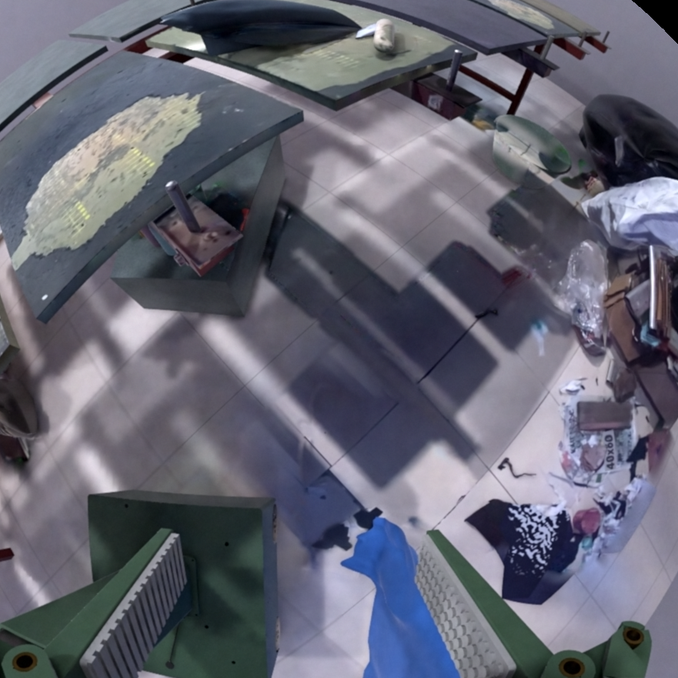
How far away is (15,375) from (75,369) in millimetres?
431

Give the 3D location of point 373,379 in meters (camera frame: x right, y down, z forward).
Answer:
(0.123, 0.140, 1.231)

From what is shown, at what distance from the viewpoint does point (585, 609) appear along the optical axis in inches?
36.71

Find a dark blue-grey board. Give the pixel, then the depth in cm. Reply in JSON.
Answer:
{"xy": [45, 179], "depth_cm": 37.1}

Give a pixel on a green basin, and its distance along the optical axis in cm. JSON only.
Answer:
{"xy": [507, 152], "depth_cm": 149.3}

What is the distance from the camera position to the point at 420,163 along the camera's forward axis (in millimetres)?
1615

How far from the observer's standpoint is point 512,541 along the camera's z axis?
103.4 cm

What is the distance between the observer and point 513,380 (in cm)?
125.4

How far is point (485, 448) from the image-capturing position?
116.3cm

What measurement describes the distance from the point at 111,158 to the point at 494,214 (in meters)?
1.604

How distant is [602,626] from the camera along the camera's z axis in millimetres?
892

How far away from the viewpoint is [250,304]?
131.0 cm

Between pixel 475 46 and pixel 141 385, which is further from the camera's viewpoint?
pixel 141 385

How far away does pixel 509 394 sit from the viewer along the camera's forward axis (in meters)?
1.235

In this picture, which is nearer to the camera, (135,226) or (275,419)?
(135,226)

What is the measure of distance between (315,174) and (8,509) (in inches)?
85.24

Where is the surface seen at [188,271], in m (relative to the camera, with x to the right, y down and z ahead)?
(-0.472, -0.227, 1.033)

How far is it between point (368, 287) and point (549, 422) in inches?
35.54

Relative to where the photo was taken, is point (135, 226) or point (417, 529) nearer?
point (135, 226)

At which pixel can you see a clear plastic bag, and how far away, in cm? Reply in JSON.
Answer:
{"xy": [591, 280], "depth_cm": 131.5}

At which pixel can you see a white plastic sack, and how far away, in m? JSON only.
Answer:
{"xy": [662, 223], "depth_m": 1.003}
